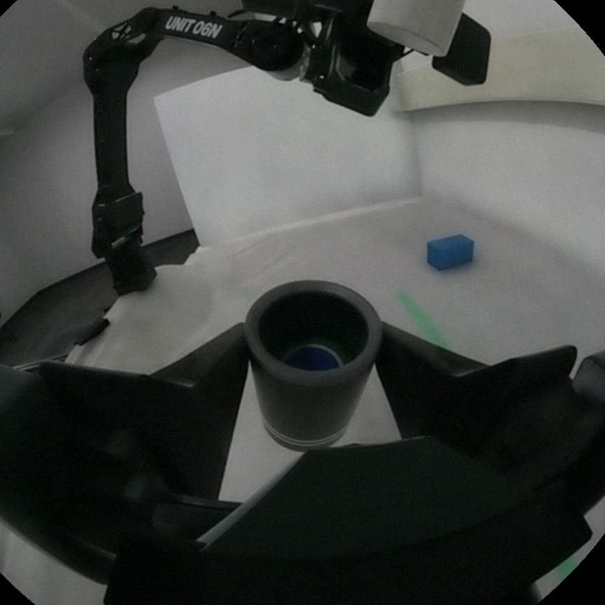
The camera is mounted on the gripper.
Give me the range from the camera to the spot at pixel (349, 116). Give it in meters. 0.691
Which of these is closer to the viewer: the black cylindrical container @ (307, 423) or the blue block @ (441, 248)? black cylindrical container
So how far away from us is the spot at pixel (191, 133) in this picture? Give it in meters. 0.636
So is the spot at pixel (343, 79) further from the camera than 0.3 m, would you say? no
